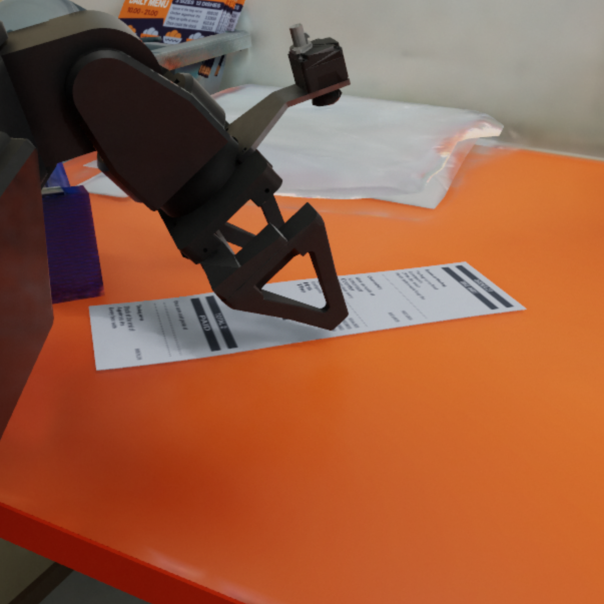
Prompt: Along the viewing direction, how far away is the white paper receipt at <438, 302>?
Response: 56.7 centimetres

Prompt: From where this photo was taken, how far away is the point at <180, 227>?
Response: 47.4 centimetres

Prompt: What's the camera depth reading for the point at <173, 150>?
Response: 44.4 centimetres

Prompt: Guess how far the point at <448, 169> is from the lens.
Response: 79.8 centimetres

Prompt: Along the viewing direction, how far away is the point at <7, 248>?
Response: 28.3 centimetres

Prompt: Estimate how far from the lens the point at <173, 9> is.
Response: 102.3 centimetres

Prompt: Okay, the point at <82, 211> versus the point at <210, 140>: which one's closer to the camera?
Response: the point at <210, 140>

